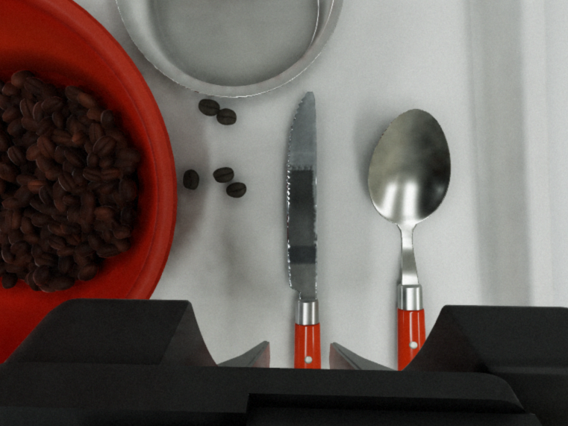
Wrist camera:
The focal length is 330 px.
What's the distance to the red handled spoon seen at (402,167) from the camera position? Use a full sentence.
Answer: The red handled spoon seen at (402,167) appears at a camera distance of 17.5 cm.
Guess how far the spot at pixel (431,164) is from the lens. Use a full sentence.
Answer: The distance from the camera to the spot at pixel (431,164) is 17.0 cm.
How far away does the red handled knife seen at (304,323) sit from the point where this was shot? Use a full sentence.
Answer: As far as I can tell, the red handled knife seen at (304,323) is 18.3 cm from the camera.
What is the depth value of the spot at pixel (204,156)? Use a full sentence.
Answer: The camera is separated from the spot at pixel (204,156) by 17.9 cm.
Report the depth value at the spot at pixel (32,288). Use a full sentence.
Answer: As far as I can tell, the spot at pixel (32,288) is 16.4 cm from the camera.
Estimate depth: the spot at pixel (423,74). Use a full sentence.
Answer: From the viewpoint of this photo, the spot at pixel (423,74) is 17.6 cm away.
